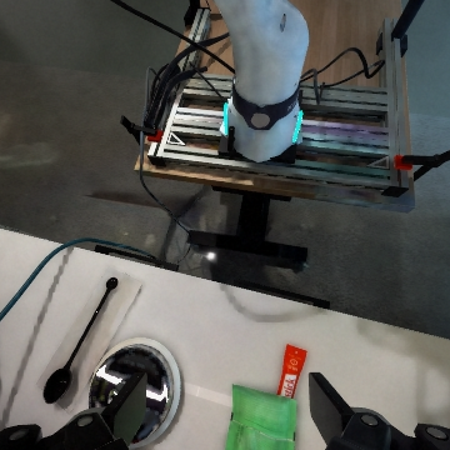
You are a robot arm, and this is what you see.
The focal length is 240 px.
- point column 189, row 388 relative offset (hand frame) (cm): left 6.2, down 14.1, forward 27.9
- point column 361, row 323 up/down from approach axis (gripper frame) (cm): down 3.9
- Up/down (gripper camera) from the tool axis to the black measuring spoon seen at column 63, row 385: down
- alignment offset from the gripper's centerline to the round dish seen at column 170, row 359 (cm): left 9.3, down 9.4
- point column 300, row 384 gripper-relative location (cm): right 12.0, down 13.0, forward 27.0
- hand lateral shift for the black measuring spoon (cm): left 27.7
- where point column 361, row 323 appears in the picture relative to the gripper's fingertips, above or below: above
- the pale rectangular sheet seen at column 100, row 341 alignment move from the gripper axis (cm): left 22.5, down 7.6
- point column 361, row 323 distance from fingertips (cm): 36.7
